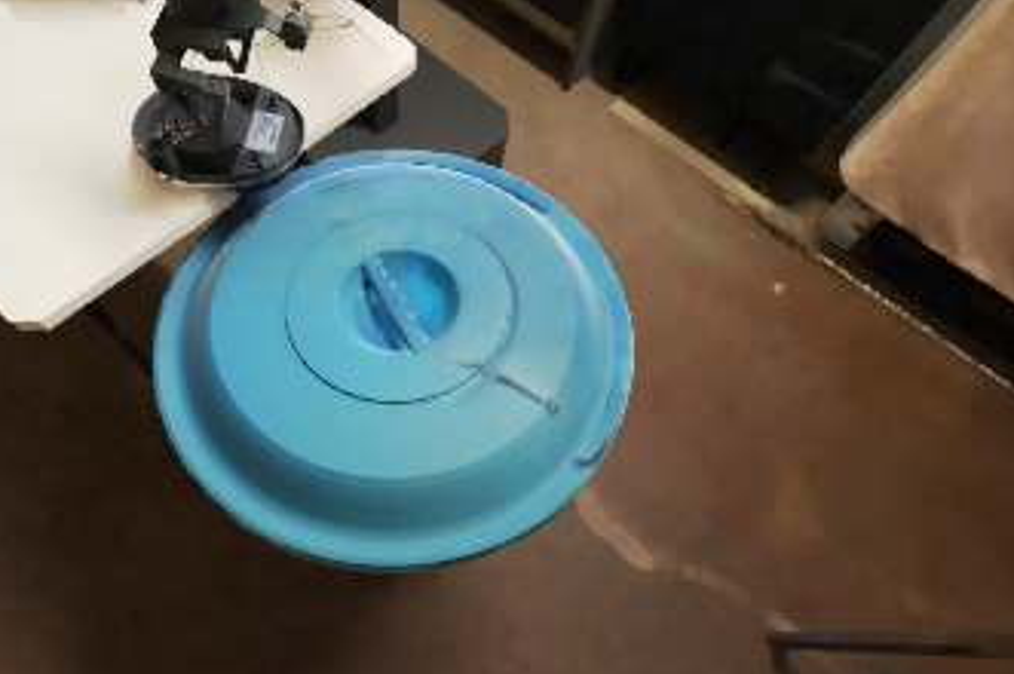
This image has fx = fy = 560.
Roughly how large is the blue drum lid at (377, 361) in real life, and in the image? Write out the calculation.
Actual size ~ 56.6 cm
Endpoints: (153, 361), (633, 361)
Apparent size = 633 - 153 = 480 px
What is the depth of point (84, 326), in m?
1.47
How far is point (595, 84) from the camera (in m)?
2.00
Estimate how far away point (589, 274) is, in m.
0.72
